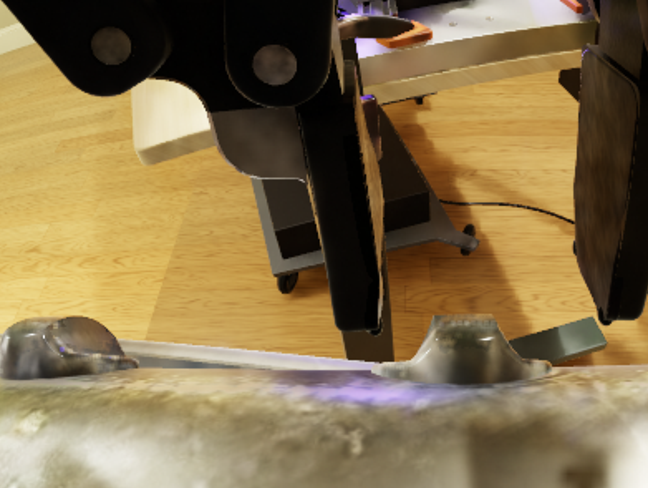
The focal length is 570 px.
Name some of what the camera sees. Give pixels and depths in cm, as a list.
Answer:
- burner knob (443, 357): 13.0 cm

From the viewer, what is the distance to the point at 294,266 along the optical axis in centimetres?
130.5

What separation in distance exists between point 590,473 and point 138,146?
47.9cm

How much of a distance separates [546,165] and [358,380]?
1589 millimetres

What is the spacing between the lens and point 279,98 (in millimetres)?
64

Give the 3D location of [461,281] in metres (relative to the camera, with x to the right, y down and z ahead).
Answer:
(0.326, 0.083, 1.328)

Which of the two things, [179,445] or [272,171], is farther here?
[179,445]

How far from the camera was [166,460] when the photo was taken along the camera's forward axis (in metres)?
0.112

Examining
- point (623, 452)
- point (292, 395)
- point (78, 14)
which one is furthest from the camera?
point (292, 395)

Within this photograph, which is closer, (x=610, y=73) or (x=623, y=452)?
(x=610, y=73)

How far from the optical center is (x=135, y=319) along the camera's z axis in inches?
55.29

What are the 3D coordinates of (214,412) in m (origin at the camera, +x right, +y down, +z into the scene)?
(-0.024, 0.038, 0.122)

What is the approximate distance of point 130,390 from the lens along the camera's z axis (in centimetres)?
13.3

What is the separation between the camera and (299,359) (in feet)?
0.784

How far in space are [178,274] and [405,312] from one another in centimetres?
60.7

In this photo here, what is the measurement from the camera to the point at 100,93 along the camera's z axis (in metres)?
0.064

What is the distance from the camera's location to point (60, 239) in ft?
5.521

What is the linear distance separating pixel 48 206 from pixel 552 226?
5.233 ft
